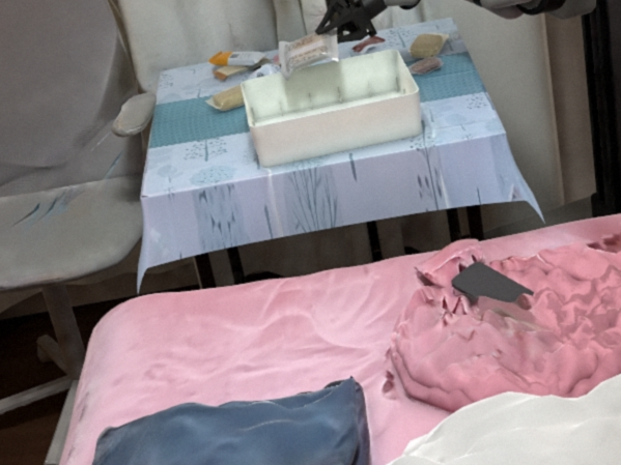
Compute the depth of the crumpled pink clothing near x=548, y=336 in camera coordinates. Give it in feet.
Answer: roughly 6.4 feet
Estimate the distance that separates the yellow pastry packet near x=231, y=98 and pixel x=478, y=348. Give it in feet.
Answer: roughly 3.2 feet
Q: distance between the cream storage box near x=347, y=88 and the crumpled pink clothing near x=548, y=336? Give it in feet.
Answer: roughly 2.8 feet
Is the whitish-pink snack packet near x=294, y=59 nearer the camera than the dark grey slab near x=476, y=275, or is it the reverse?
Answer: the dark grey slab
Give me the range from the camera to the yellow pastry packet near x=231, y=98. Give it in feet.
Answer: roughly 8.9 feet
